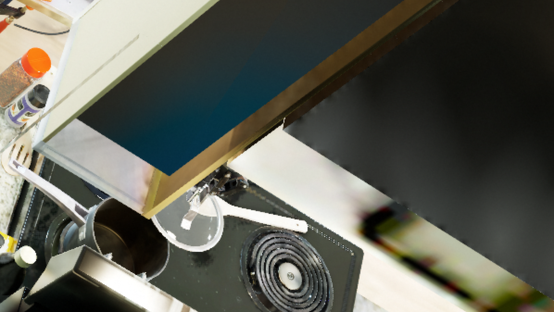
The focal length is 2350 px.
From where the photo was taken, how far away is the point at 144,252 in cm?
456.8

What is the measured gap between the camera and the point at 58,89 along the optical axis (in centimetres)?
391.7

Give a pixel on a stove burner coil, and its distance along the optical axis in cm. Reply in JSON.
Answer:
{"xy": [287, 278], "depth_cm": 482.6}

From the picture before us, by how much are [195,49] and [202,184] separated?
0.859 meters

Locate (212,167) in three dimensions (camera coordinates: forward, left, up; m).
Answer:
(3.814, 0.104, -0.018)

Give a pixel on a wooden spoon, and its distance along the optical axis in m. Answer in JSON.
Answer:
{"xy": [282, 223], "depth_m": 4.887}

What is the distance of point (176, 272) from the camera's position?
15.299 feet

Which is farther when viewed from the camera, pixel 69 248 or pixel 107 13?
pixel 69 248

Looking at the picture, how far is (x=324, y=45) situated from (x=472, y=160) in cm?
30.6

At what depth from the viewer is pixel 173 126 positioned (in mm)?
3771

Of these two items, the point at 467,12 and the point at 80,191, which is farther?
the point at 80,191

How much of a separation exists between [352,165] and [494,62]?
34.9cm

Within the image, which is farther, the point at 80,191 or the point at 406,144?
the point at 80,191

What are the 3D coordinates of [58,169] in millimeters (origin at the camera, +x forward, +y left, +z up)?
(4595, 426, -27)

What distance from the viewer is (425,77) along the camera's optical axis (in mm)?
3525

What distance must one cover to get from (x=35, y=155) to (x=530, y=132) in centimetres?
136.9

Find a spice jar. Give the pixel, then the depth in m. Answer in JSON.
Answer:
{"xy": [15, 86], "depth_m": 4.592}

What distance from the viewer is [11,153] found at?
461.5 centimetres

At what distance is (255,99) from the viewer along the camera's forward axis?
368.2 cm

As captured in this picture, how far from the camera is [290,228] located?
4.896m
